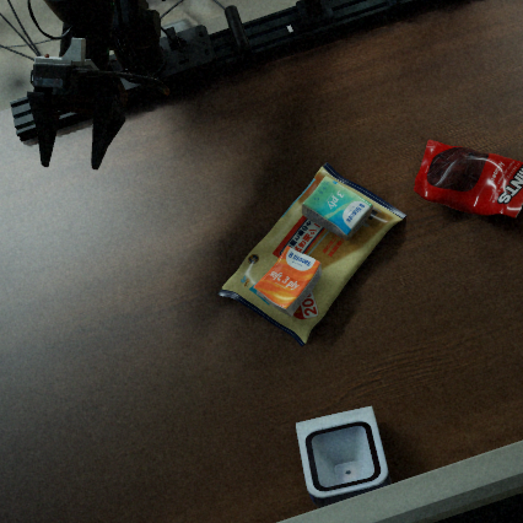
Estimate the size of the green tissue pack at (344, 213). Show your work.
True span ~ 7.4 cm
Edge pixels: (311, 194), (363, 224)
Apparent span = sqrt((363 - 311)**2 + (224 - 194)**2) = 60 px
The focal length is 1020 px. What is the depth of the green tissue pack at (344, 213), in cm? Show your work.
Distance from the camera = focal length * true span / apparent span = 1020 * 7.4 / 60 = 125.8 cm
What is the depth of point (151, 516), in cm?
117.4
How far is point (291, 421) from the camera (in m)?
1.197
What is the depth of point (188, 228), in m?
1.340
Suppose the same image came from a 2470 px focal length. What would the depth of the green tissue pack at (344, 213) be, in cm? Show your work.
Distance from the camera = focal length * true span / apparent span = 2470 * 7.4 / 60 = 304.6 cm
